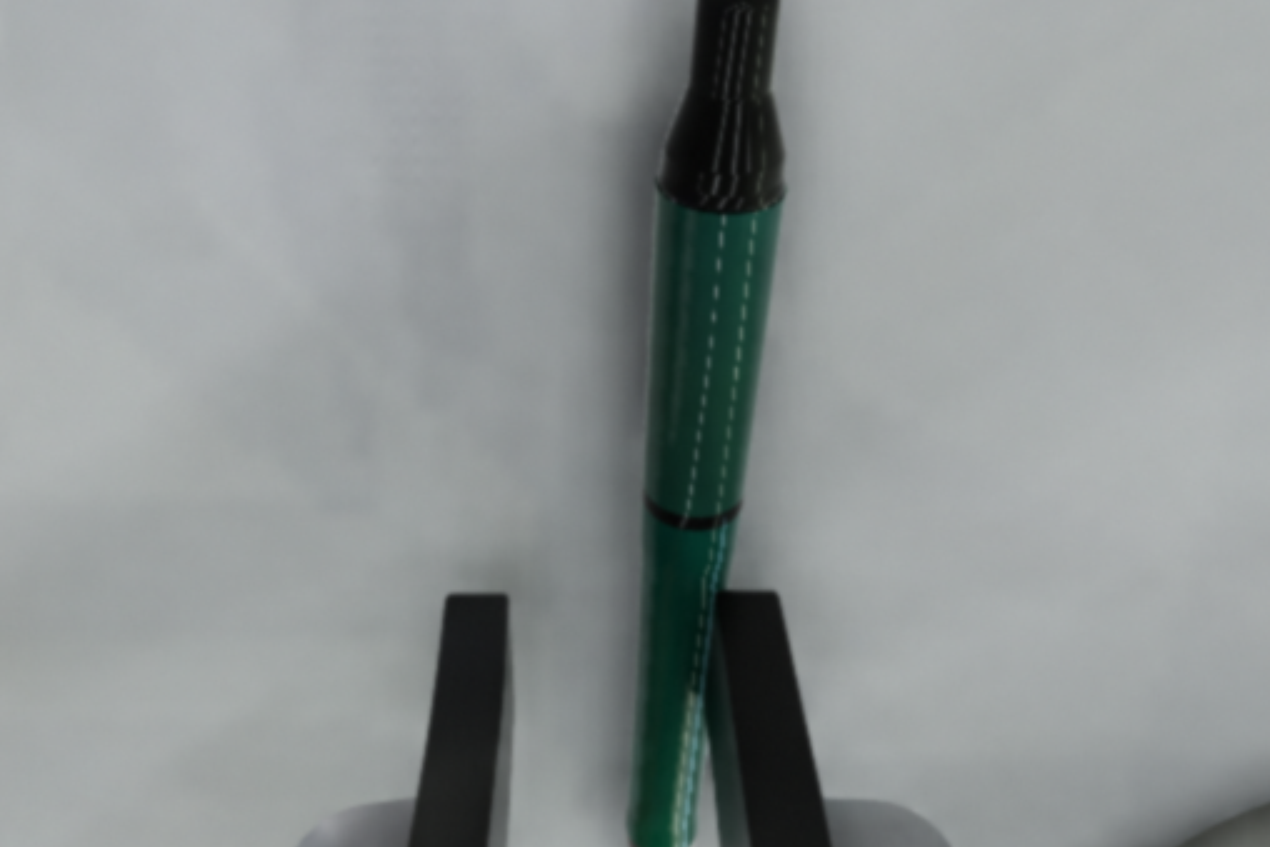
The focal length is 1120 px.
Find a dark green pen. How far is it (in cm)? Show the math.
Pixel: (701, 406)
Endpoints: (652, 248), (776, 255)
Size in the image = √((776 − 652)² + (255 − 248)²) = 124 px
Real size ≈ 1.1 cm
Depth = focal length × real size / size in the image = 1120 × 1.1 / 124 = 9.9 cm
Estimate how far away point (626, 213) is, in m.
0.115
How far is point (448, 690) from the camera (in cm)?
11.4
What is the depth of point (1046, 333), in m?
0.122
